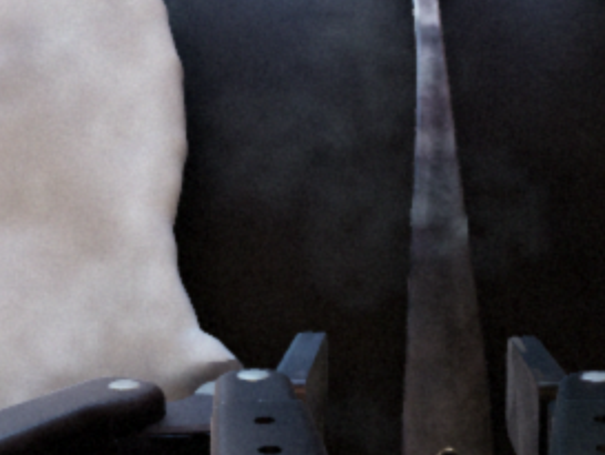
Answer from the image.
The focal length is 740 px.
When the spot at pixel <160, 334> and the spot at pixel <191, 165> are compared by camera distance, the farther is the spot at pixel <191, 165>.
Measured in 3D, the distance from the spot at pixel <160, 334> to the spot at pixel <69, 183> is five centimetres.
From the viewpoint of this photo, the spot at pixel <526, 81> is twenty centimetres away.
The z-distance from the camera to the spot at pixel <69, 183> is seventeen centimetres.
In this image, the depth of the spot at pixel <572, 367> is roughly sixteen centimetres.
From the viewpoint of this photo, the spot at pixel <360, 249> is eighteen centimetres away.
